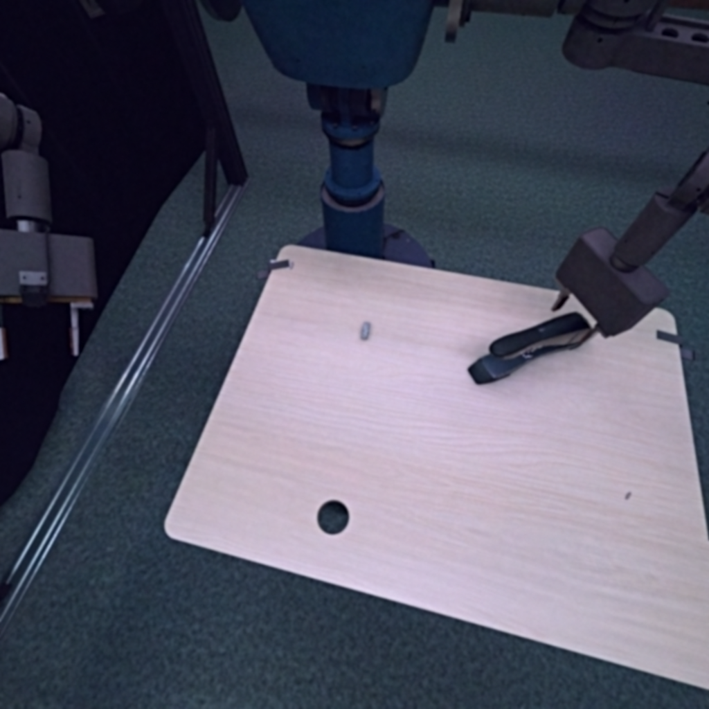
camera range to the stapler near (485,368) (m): 0.699
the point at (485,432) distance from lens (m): 0.661
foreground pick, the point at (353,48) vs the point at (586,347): point at (353,48)
